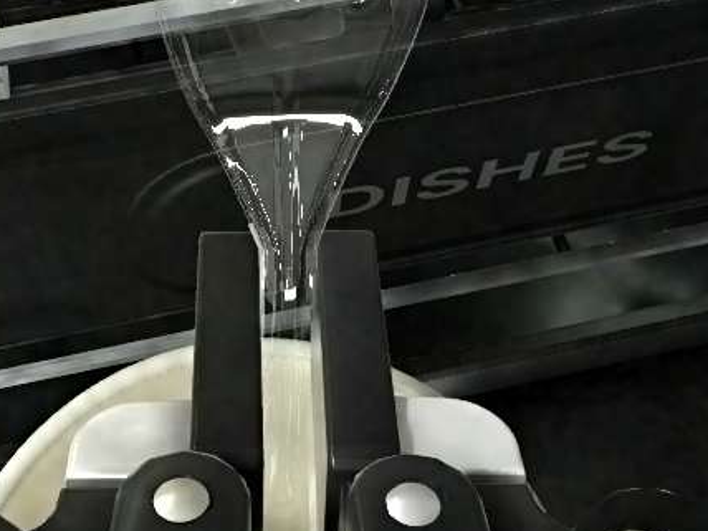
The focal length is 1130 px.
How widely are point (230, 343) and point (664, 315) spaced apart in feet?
0.553

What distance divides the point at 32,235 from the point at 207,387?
0.077 m

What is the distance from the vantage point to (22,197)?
0.168 metres

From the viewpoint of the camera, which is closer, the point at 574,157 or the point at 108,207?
the point at 108,207

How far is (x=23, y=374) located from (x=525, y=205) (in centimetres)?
10.3

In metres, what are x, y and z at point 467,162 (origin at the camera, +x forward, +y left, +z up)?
(0.197, -0.020, 0.018)

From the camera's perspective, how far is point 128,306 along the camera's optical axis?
208 mm

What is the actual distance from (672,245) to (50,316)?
5.18 inches

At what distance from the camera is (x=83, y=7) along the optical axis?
267mm

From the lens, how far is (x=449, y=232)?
0.218 meters

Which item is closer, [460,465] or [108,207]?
[460,465]

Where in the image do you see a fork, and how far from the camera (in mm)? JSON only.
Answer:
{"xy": [245, 62], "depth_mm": 119}

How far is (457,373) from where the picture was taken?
0.851 ft

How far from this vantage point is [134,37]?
0.469 ft

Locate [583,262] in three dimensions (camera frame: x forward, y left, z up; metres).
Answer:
(0.244, -0.048, 0.001)

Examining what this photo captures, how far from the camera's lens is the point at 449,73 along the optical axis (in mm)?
170

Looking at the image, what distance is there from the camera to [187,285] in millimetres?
209

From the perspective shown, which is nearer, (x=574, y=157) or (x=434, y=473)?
(x=434, y=473)
